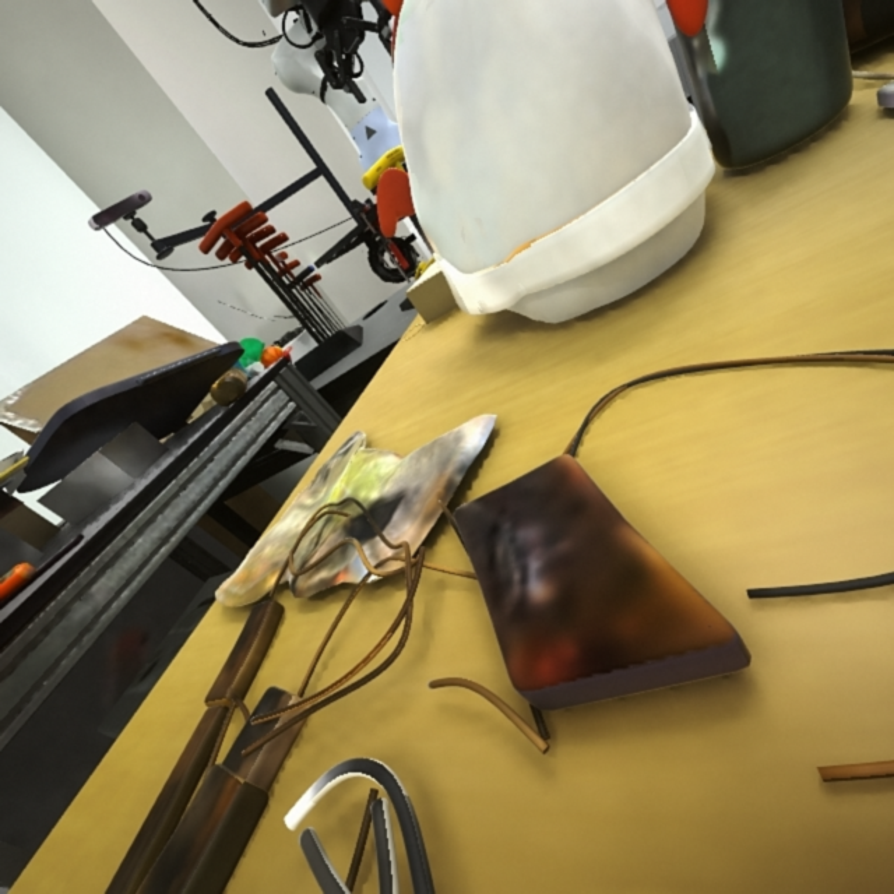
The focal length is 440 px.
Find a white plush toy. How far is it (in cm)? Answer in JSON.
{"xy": [567, 116], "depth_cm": 19.7}
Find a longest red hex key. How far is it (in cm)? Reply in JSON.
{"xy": [243, 208], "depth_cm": 73.9}
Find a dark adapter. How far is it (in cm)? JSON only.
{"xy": [570, 602], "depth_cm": 11.2}
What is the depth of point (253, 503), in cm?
144.3
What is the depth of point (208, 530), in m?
1.30
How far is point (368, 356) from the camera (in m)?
0.72
